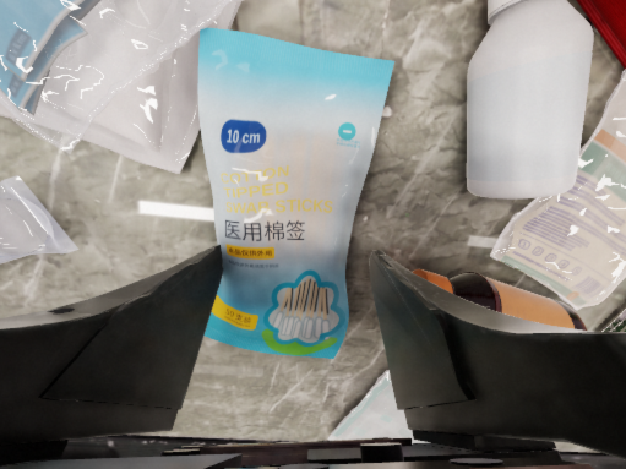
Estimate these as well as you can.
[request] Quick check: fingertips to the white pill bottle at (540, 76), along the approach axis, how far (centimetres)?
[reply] Estimated 2.8 centimeters.
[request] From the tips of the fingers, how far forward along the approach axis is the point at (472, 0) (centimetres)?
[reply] Looks like 8.8 centimeters.
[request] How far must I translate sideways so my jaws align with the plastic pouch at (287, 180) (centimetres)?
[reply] Maybe 0.3 centimeters left.
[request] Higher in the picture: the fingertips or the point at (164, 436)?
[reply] In the picture, the fingertips appear higher than the point at (164, 436).
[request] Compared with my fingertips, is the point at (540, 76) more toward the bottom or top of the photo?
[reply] The point at (540, 76) is closer to the top edge than the fingertips.
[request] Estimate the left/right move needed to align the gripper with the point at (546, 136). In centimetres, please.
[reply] Around 10.8 centimeters right.
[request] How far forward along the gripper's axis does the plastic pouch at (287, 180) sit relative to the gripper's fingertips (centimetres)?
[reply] Looks like 1.8 centimeters.
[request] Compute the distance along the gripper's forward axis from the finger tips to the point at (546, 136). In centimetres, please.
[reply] 1.4 centimeters more.
